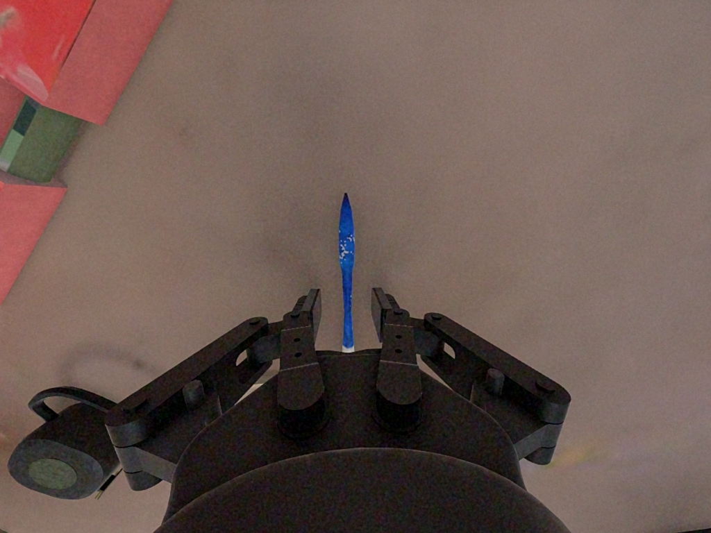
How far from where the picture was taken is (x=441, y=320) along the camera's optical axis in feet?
0.353

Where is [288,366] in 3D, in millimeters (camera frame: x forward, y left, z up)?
(69, 21, -32)

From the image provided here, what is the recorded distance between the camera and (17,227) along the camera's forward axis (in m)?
0.127

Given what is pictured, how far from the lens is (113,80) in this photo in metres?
0.117

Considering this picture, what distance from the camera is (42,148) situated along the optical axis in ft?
0.376

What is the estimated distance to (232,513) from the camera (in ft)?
0.075

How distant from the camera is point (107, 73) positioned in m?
0.113

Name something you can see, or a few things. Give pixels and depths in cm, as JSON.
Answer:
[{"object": "black tape measure", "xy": [77, 432], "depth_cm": 15.4}]

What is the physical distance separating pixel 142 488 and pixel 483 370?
11.3 centimetres

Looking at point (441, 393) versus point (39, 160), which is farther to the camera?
point (39, 160)

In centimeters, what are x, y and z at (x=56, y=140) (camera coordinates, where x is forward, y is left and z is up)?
(11.6, 16.1, 6.8)

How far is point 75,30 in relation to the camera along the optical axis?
95 millimetres

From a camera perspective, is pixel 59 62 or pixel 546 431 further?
pixel 59 62

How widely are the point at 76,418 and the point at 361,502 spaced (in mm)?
263

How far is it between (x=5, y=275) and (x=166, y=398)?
19.0 cm

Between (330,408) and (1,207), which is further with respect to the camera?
(1,207)

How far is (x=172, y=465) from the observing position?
0.054 meters

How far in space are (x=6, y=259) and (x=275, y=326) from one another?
0.591 feet
